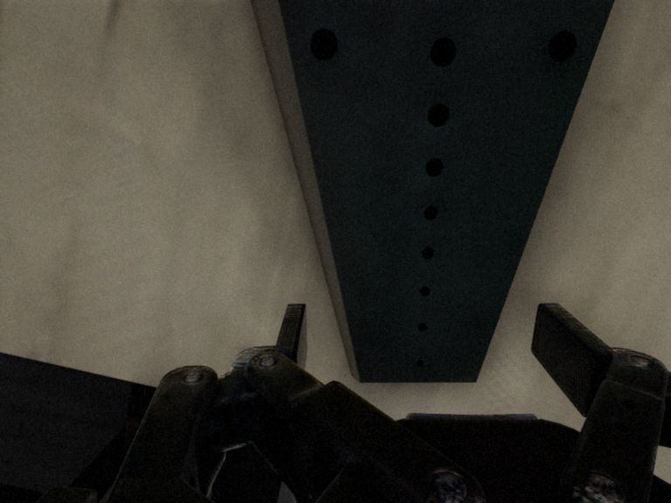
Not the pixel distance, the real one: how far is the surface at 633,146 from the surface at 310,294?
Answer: The distance is about 149 millimetres.
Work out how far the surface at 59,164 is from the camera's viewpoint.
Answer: Roughly 170 millimetres from the viewpoint.
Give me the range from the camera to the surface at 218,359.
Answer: Depth: 180 millimetres.
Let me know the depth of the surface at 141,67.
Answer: Estimated at 166 millimetres.
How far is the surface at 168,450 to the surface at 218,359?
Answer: It comes to 100 millimetres.
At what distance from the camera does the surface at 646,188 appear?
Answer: About 174 millimetres.
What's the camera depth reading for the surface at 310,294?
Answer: About 177 millimetres from the camera.
